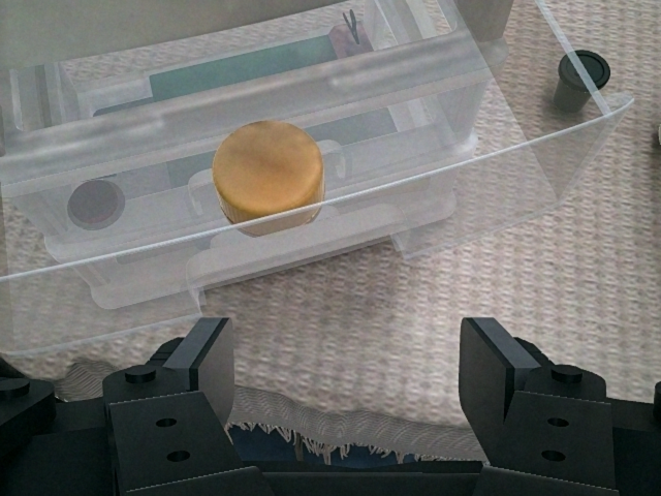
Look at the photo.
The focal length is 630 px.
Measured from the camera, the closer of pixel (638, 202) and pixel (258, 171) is pixel (258, 171).
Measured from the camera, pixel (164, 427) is 3.0 inches away.
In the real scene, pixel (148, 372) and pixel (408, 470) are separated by 1.8 inches, point to point.
